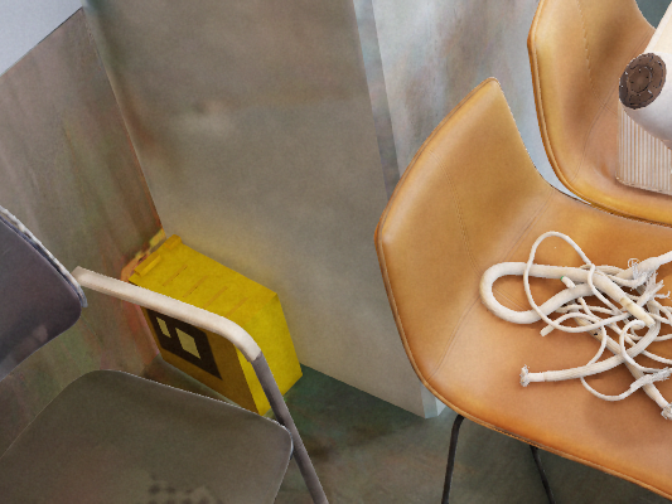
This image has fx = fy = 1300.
> If you measured straight from pixel (x=175, y=492) to the thick white rope at (x=497, y=310) with a ruler, what would you get in feet? Tell me briefly.
It's about 2.0 ft.
> Compute the depth of the white cord at (x=662, y=373) in camera coordinates. Use feet. Tell me briefly.
That's 5.9 ft.
> Which is closer to where the photo was taken from, pixel (x=590, y=24) or pixel (x=177, y=340)? Tell me briefly.
Should be pixel (x=590, y=24).
> Length of the straight line joining pixel (x=107, y=475) and pixel (x=59, y=309) in feet? Tell me briefly.
0.9 ft or so.
> How far from the camera would you say the thick white rope at (x=497, y=310) is in feet? Tell me briefly.
About 6.2 ft from the camera.
> Pixel (x=175, y=492) vs pixel (x=581, y=415): is the first one farther from the camera?
Yes.
> What's the depth of pixel (x=175, y=440) in this frame in feet? Tell me briefly.
I'd say 7.1 ft.
